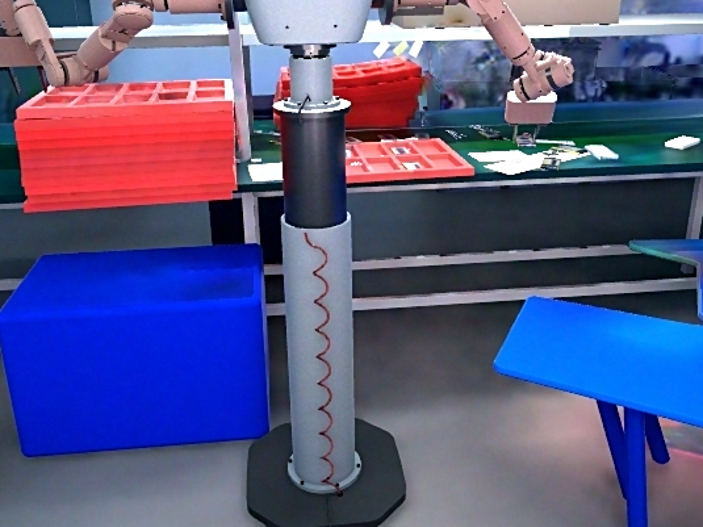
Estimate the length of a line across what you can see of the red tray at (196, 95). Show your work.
Actual size ≈ 57.8 cm
Edges: (25, 102), (233, 95)
Size in pixels = √((233 - 25)² + (102 - 95)²) = 208 px
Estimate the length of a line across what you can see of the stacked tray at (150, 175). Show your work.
Actual size ≈ 58.5 cm
Edges: (21, 182), (233, 169)
Size in pixels = √((233 - 21)² + (182 - 169)²) = 212 px
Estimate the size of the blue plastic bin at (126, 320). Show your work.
Actual size ≈ 75.1 cm
Edges: (2, 357), (267, 341)
Size in pixels = √((267 - 2)² + (357 - 341)²) = 265 px
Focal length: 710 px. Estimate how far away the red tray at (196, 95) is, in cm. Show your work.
Depth = focal length × actual size / size in pixels = 710 × 57.8 / 208 = 197.3 cm
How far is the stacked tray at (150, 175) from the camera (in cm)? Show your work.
Depth = focal length × actual size / size in pixels = 710 × 58.5 / 212 = 195.9 cm
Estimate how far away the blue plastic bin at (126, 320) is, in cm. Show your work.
Depth = focal length × actual size / size in pixels = 710 × 75.1 / 265 = 201.2 cm
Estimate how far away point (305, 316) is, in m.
1.799
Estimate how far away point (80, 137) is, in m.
1.960
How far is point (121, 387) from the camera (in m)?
2.105
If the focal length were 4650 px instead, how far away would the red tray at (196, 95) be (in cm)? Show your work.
Depth = focal length × actual size / size in pixels = 4650 × 57.8 / 208 = 1292.2 cm
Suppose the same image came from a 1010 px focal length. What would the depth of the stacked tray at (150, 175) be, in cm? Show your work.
Depth = focal length × actual size / size in pixels = 1010 × 58.5 / 212 = 278.7 cm
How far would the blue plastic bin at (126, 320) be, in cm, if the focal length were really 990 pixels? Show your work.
Depth = focal length × actual size / size in pixels = 990 × 75.1 / 265 = 280.6 cm
